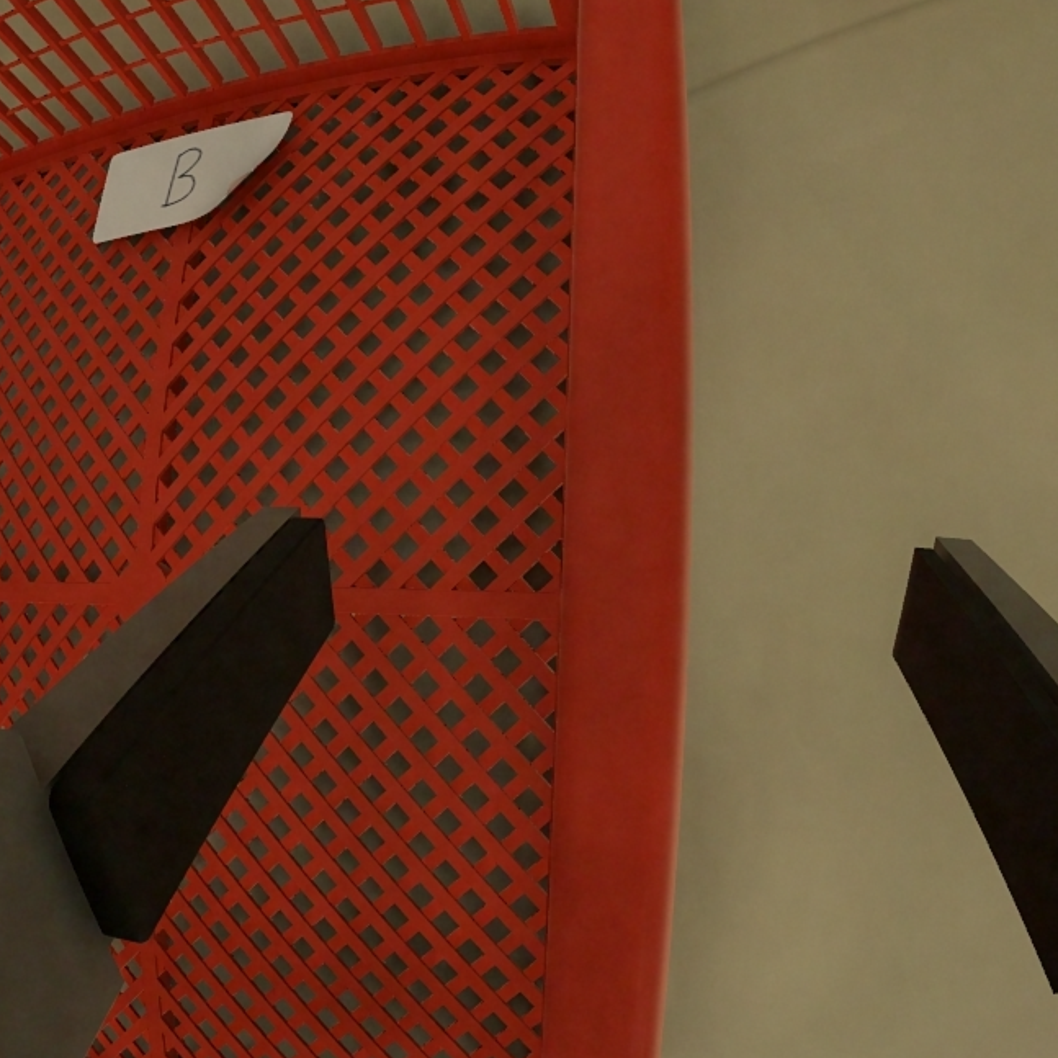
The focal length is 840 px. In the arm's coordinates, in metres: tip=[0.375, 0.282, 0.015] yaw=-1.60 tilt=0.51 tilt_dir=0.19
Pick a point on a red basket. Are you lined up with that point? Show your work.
Red basket: pixel (636, 94)
Where the gripper would land: (621, 586)
Gap right in the picture ≈ 0.000 m
Gap up in the picture ≈ 0.060 m
Picture right, in the arm's axes = (cos(yaw), sin(yaw)) = (cos(-1.60), sin(-1.60)) = (-0.029, -1.000)
Picture up, in the arm's axes = (-sin(yaw), cos(yaw)) = (1.000, -0.029)
Move = gap right × picture right + gap up × picture up = 0.000 × (-0.029, -1.000) + 0.060 × (1.000, -0.029) = (0.060, -0.002) m
New position = tip + move = (0.375, 0.282) + (0.060, -0.002) = (0.435, 0.280) m
Length of the move = √(0.060² + (-0.002)²) = 0.060 m
Lined up (within 0.02 m)? 0.060 ≥ 0.02, so no
